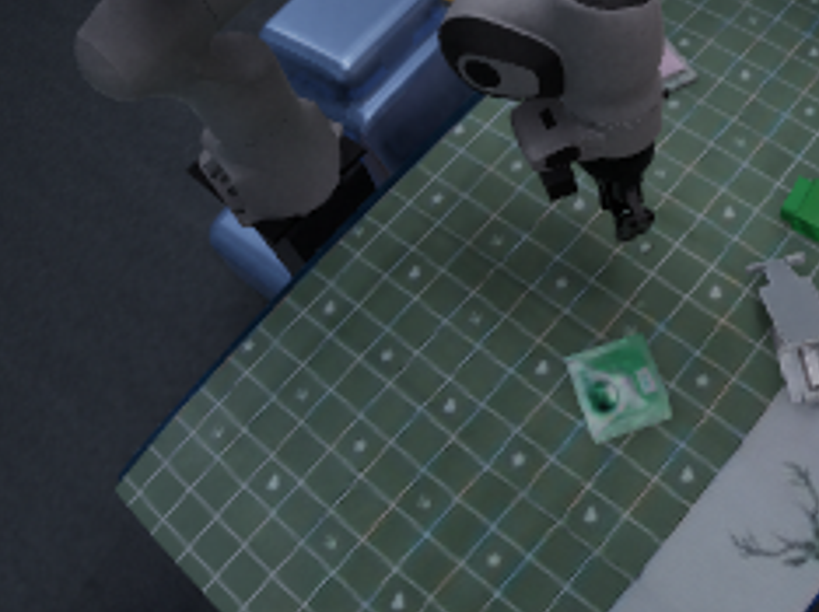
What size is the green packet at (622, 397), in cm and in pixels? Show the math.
Physical size ≈ 9.6 cm
Edges: (605, 346), (633, 429)
Size in the image = √((633 - 605)² + (429 - 346)²) = 88 px
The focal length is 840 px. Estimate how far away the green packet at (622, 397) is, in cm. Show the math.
Distance from the camera = focal length · physical size / size in the image = 840 · 9.6 / 88 = 91.6 cm
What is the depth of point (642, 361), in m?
0.89
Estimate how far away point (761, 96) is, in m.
1.02
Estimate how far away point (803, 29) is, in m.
1.06
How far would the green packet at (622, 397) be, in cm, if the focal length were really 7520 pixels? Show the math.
Distance from the camera = focal length · physical size / size in the image = 7520 · 9.6 / 88 = 820.4 cm
